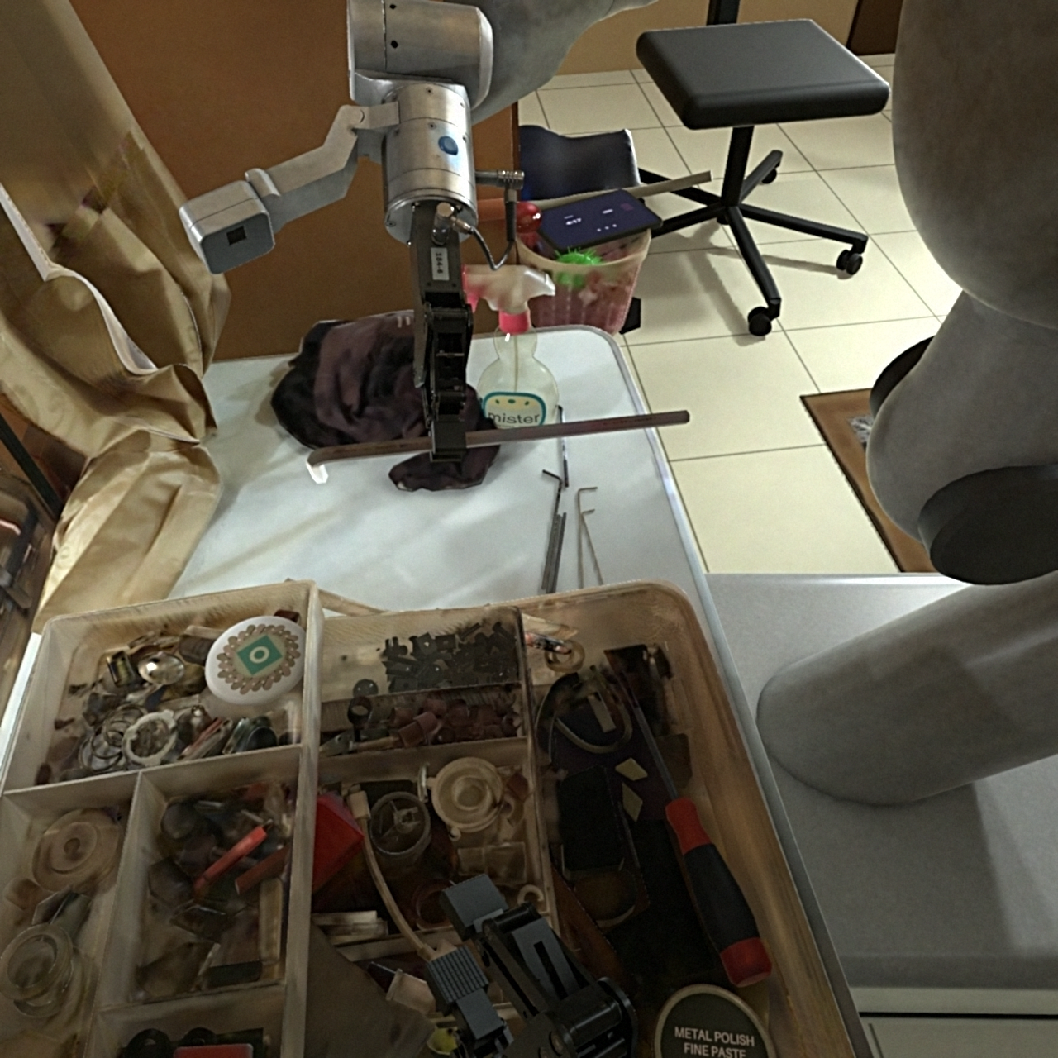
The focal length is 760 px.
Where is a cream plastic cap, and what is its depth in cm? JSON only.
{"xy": [474, 784], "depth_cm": 44.8}
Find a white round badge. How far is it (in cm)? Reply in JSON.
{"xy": [269, 657], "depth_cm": 43.7}
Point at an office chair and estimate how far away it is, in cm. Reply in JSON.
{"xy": [731, 92], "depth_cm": 156.1}
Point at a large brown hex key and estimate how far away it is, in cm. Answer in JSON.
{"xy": [584, 425], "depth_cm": 45.5}
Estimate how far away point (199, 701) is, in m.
0.442
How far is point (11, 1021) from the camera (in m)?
0.345
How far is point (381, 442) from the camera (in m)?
0.427
